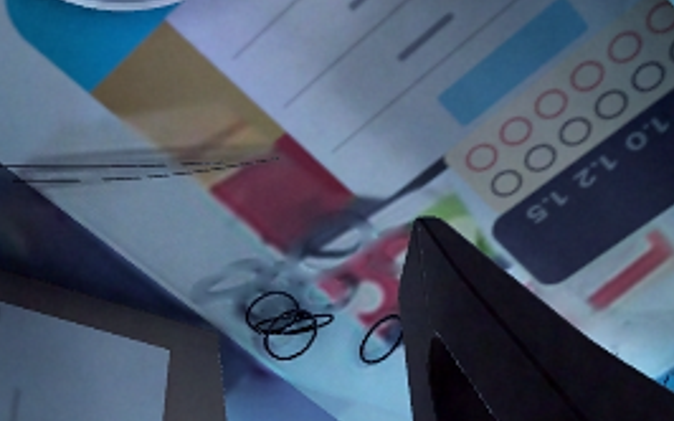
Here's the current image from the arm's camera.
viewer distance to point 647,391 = 3.2 in
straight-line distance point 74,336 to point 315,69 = 4.3 in
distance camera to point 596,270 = 13.1 in
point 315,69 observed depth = 10.6 in
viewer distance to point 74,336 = 10.9 in
